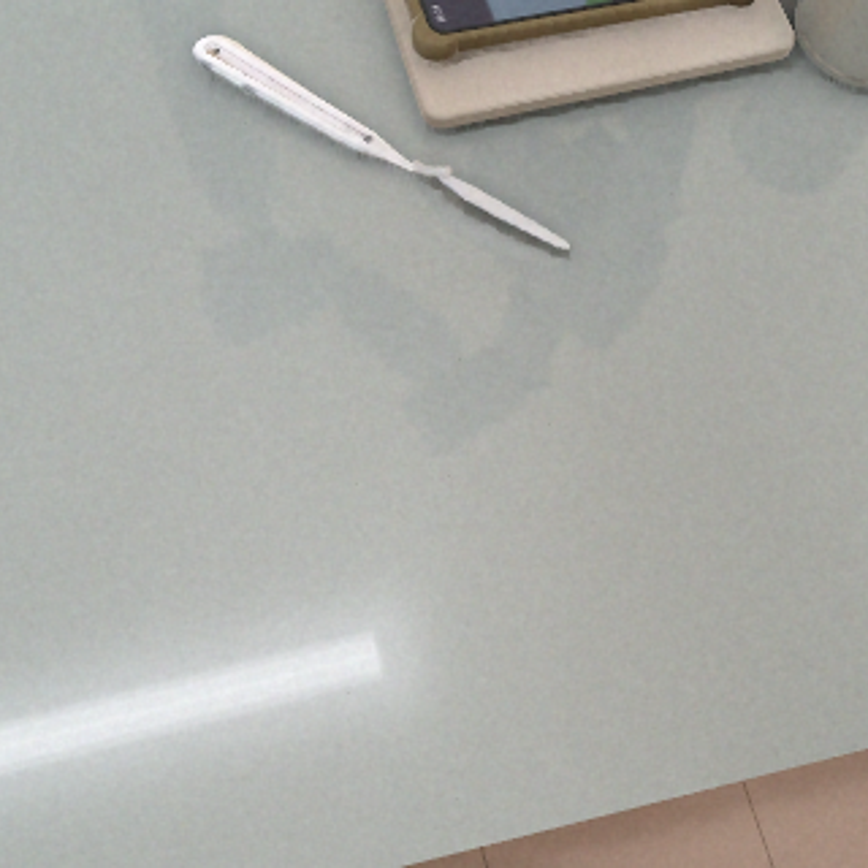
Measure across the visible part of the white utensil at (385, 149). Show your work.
Physical size ≈ 18.2 cm
Edges: (198, 43), (554, 246)
Apparent size = √((554 - 198)² + (246 - 43)²) = 410 px
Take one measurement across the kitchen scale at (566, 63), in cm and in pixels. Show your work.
Physical size ≈ 16.2 cm
Edges: (404, 63), (758, 63)
Apparent size = 758 - 404 = 354 px
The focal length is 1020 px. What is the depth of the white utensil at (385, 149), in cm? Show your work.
Distance from the camera = focal length × physical size / apparent size = 1020 × 18.2 / 410 = 45.3 cm
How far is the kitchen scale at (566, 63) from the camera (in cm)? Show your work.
Distance from the camera = focal length × physical size / apparent size = 1020 × 16.2 / 354 = 46.7 cm
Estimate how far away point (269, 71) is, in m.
0.447
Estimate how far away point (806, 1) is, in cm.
46.5
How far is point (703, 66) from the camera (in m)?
0.456
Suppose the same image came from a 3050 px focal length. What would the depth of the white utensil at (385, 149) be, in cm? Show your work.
Distance from the camera = focal length × physical size / apparent size = 3050 × 18.2 / 410 = 135.4 cm
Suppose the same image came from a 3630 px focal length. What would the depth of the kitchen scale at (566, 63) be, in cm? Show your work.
Distance from the camera = focal length × physical size / apparent size = 3630 × 16.2 / 354 = 166.1 cm
